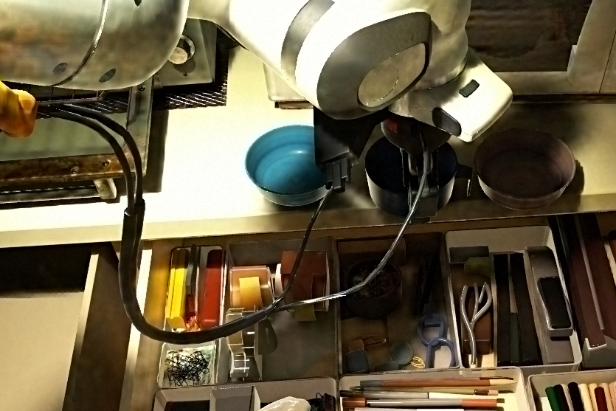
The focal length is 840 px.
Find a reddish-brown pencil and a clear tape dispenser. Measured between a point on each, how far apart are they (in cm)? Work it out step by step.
Reddish-brown pencil: pixel (358, 388), depth ≈ 103.5 cm
Clear tape dispenser: pixel (254, 342), depth ≈ 104.7 cm
Offset across the image ≈ 14.1 cm
Depth offset = 104.7 - 103.5 = 1.2 cm
Straight-line distance = √(offset across the image² + depth offset²) = √(14.1² + 1.2²) = 14.2 cm
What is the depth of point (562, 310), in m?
1.06
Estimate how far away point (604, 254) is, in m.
1.12
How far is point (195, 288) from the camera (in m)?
1.13
